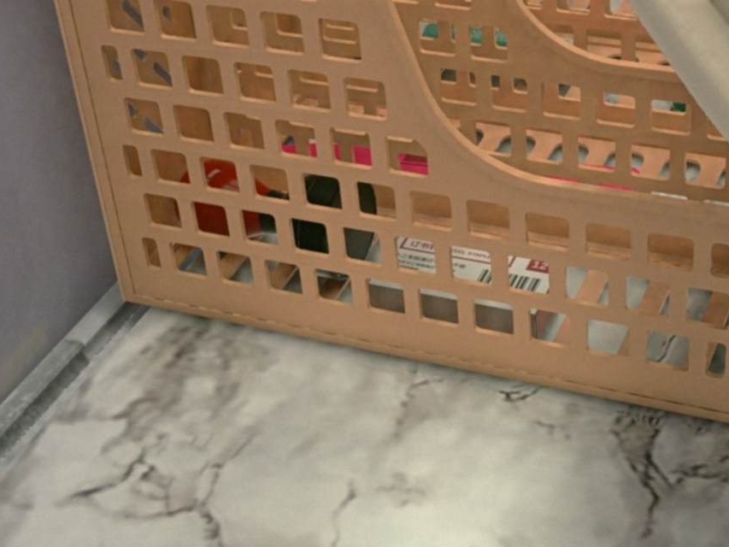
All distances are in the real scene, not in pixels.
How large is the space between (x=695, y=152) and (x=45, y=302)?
0.28 metres

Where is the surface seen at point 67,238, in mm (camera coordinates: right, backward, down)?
(-119, -639, -14)

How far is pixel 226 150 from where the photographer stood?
22.11 inches

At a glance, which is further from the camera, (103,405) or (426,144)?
(103,405)

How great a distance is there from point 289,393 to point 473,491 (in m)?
0.09

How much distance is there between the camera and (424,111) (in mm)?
516

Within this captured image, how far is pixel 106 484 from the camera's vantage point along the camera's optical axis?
54.7cm

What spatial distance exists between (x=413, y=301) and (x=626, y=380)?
8.0cm

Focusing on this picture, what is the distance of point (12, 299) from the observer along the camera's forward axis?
61.4 cm

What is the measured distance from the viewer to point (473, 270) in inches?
23.36

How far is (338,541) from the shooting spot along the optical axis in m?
0.52

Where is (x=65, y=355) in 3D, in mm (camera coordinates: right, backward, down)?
(-118, -628, 33)

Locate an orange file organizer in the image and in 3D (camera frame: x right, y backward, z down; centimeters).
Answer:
(476, 188), at (3.7, -52.7, -2.8)

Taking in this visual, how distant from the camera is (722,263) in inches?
23.76

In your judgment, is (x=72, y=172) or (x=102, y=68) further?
(x=72, y=172)

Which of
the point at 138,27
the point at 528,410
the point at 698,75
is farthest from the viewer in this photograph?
the point at 138,27

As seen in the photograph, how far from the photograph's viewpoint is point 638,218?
1.664ft

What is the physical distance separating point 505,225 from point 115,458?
0.18 meters
